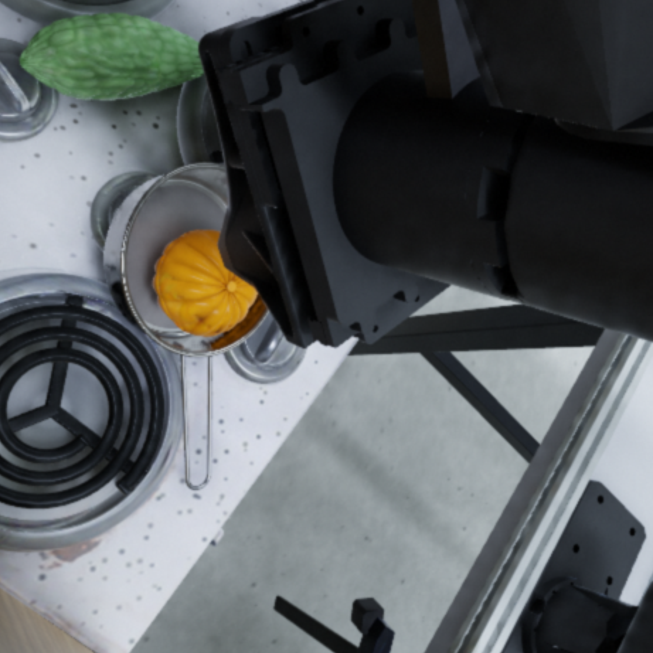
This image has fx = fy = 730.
Prompt: What is the distance between the camera and the green toy vegetable near (60,64)? Give it in cm.
Response: 33.6

Prompt: what is distance of pixel (95,604) to the camera
Give it in cm.
Response: 36.5

Prompt: Quick one: depth of pixel (448,61)? Give it in cm.
Response: 16.9

Prompt: Distance of pixel (431,536) from the lens? Give it in cm.
Response: 117.5

Prompt: From the camera's point of view, how much farther is pixel (91,286) than pixel (34,652)? Give it in cm.
Response: 7.3

Prompt: What distance is pixel (201,397) from the camera at? Give it in cm.
Response: 39.3

